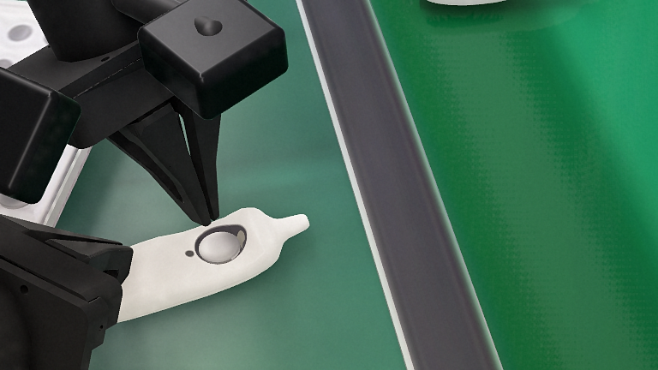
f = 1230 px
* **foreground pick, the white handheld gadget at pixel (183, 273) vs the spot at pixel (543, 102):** The white handheld gadget at pixel (183, 273)
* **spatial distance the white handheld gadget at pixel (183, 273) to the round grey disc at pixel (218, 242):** 0.025 m
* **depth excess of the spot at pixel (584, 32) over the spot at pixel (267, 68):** 0.252 m
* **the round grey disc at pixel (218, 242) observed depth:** 0.594 m
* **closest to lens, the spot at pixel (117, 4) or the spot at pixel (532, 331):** The spot at pixel (117, 4)
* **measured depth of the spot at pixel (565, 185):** 0.641 m
